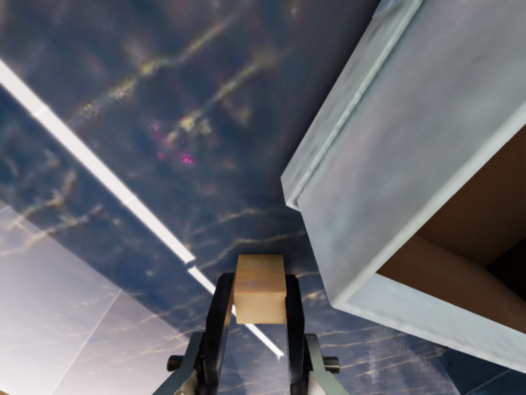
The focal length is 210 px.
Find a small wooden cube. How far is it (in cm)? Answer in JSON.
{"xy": [253, 276], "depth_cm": 12.6}
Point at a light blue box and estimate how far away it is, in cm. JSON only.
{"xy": [334, 116], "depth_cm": 7.4}
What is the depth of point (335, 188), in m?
0.06
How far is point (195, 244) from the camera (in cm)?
13.8
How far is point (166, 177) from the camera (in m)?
0.12
